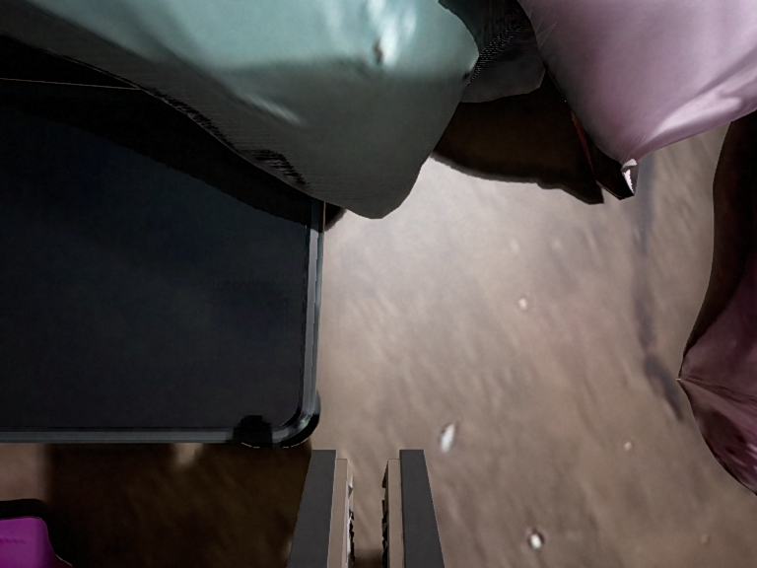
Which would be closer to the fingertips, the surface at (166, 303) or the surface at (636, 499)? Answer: The surface at (166, 303).
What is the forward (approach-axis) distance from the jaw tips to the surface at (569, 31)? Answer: 2.0 cm.
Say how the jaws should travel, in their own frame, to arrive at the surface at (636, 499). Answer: 7.4 cm to the right, then 5.3 cm down, then 6.5 cm forward.
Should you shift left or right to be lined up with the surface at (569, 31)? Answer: Right.
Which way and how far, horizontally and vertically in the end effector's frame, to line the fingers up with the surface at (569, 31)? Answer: 3.2 cm to the right, then 7.9 cm up.
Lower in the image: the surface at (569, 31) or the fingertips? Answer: The fingertips.
